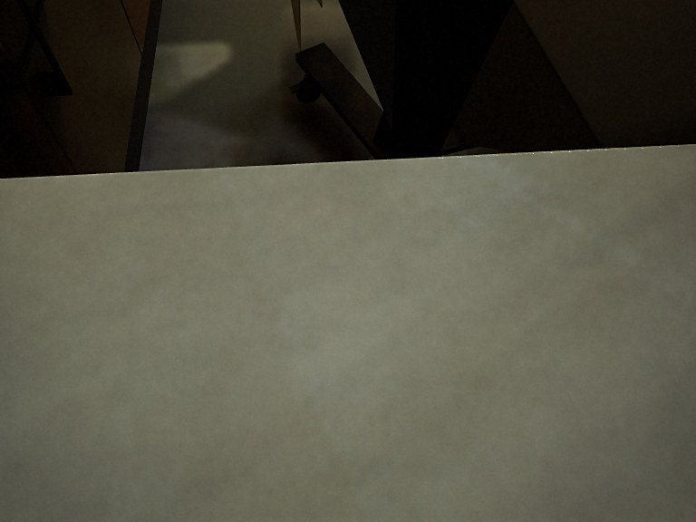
Q: How far does the point at x=323, y=137 sit from the point at x=118, y=205, in centimetres? Leave out the unit.
A: 115.1
Q: What's the depth of the point at x=390, y=60 in this frame, in centimetres? Leave out the unit.
A: 68.6
Q: Give the range difference of the point at x=323, y=137 relative to the point at x=666, y=139. I need it in centimetres. Leave out the unit.
A: 27.8
Q: How far do you reckon the point at x=532, y=466 is from the point at x=605, y=447, in centimetres? Leave out the unit.
A: 2.2
Q: Let me know the depth of the point at x=283, y=373. I need it in centimetres. Leave out the unit.
A: 19.9
